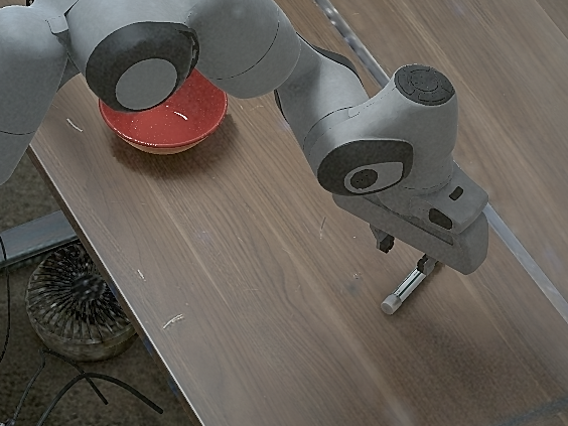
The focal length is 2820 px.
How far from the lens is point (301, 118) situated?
3.204 m

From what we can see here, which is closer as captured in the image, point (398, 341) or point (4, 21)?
point (4, 21)

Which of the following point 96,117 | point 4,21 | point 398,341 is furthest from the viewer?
point 96,117

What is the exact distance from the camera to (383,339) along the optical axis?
3410 mm

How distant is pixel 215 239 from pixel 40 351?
1.971 feet

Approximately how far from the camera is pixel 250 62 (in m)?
2.971

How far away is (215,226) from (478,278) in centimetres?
33.6

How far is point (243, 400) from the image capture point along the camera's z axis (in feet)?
10.945

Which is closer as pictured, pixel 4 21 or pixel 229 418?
pixel 4 21

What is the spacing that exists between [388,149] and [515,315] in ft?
1.255

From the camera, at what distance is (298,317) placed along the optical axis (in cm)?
342.8

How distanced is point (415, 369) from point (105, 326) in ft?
3.958

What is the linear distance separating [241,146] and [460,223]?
470 millimetres

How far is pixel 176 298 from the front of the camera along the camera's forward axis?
3440 millimetres

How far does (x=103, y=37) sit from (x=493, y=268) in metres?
0.819

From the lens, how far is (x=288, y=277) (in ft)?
11.389

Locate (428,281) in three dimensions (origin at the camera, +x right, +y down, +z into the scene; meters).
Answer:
(0.178, 0.084, 3.477)

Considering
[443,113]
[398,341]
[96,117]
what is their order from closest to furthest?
[443,113]
[398,341]
[96,117]

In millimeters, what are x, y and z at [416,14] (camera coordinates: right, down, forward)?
(179, -267, 3804)

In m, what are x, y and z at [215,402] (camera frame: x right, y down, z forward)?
(-0.081, 0.224, 3.332)

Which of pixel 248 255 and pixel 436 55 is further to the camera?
pixel 436 55

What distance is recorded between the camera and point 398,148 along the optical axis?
10.391 feet

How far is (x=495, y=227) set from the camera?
3.544m
